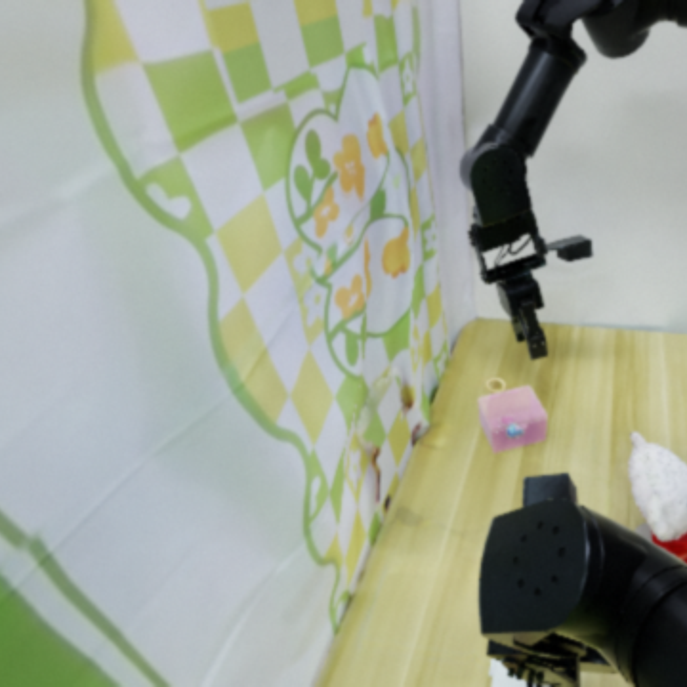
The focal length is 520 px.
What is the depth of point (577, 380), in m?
1.001
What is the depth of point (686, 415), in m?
0.902
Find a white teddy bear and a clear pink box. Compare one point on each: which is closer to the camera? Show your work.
White teddy bear: at (680, 495), depth: about 57.9 cm
Clear pink box: at (525, 411), depth: about 86.9 cm
Depths: 57.9 < 86.9
Closer: white teddy bear
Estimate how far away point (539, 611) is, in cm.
29.5
